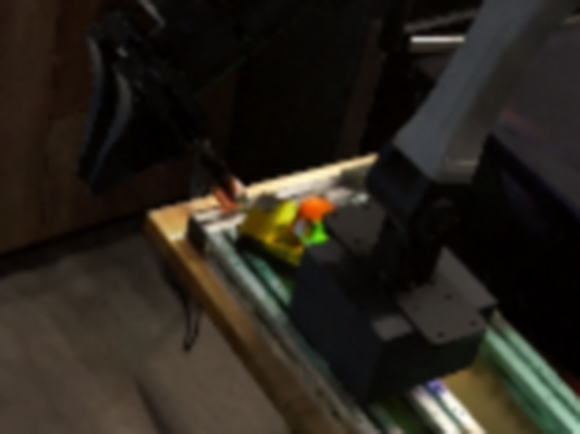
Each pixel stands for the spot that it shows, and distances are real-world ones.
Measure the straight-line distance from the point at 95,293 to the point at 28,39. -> Around 1.9 feet.
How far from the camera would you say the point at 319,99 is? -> Around 7.5 feet.
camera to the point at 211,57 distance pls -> Around 3.0 feet.
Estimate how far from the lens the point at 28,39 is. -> Around 6.7 feet.
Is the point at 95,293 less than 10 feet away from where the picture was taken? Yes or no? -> Yes.
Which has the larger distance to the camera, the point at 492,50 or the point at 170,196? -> The point at 170,196.
